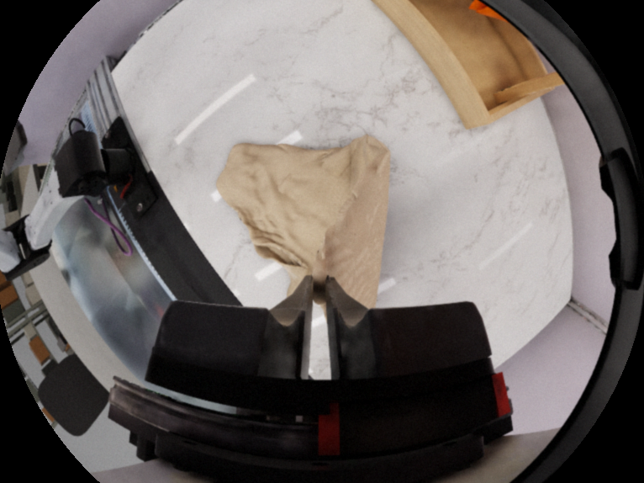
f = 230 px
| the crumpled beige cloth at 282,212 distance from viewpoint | 11.9in |
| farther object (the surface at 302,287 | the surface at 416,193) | the surface at 416,193 |
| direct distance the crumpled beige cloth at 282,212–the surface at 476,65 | 15.8in |
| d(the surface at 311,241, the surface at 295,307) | 9.0in |
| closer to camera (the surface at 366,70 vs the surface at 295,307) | the surface at 295,307 |
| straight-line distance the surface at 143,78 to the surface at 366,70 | 15.3in |
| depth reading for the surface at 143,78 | 9.4in |
